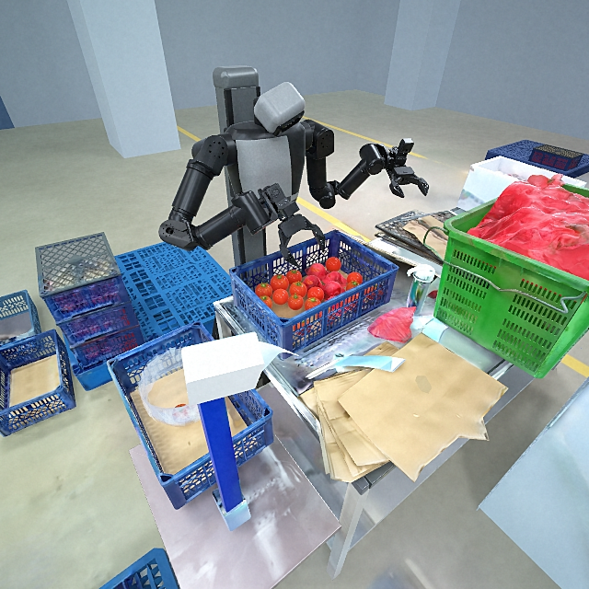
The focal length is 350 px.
Q: Is the gap between the camera and the green crate located at 492,322 smaller than 70 centimeters?
[1] Yes [2] No
A: 2
Q: From where this photo was taken, how far away is the white scale display located at 203,376?
[1] 6.8 centimeters [2] 27.1 centimeters [3] 54.1 centimeters [4] 13.5 centimeters
A: 3
Q: Could you estimate how far the blue crate located at 128,387 is from the camera?
[1] 126.4 centimeters [2] 74.7 centimeters
A: 1
